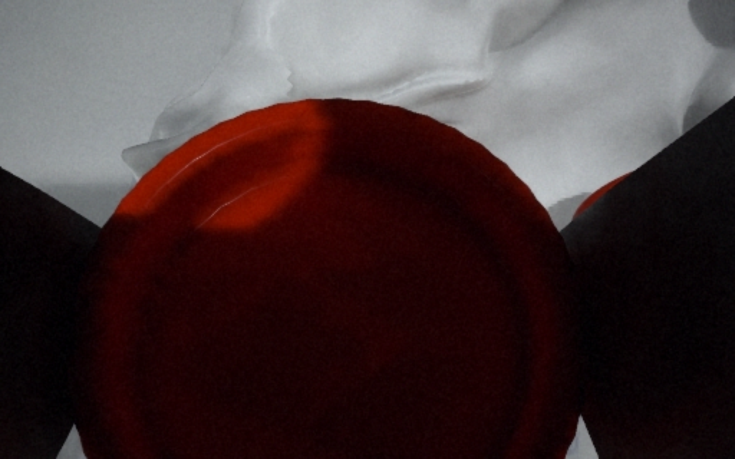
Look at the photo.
The scene depth at the spot at pixel x=46, y=261 is seventy-two millimetres.
Along the camera's viewing axis, the spot at pixel x=332, y=340 is eighty-four millimetres out.
The camera's distance to the spot at pixel x=412, y=290 comes out to eighty-six millimetres.
From where the picture was taken, the spot at pixel x=172, y=278 is about eighty-seven millimetres away.
The camera sees the spot at pixel x=358, y=373 at a depth of eighty-three millimetres.
The camera's distance to the spot at pixel x=162, y=228 comes out to eighty-five millimetres.
The estimated depth of the spot at pixel x=626, y=443 from the camera is sixty-eight millimetres.
The spot at pixel x=412, y=290 lies at a distance from the spot at pixel x=162, y=228 of about twenty-seven millimetres.
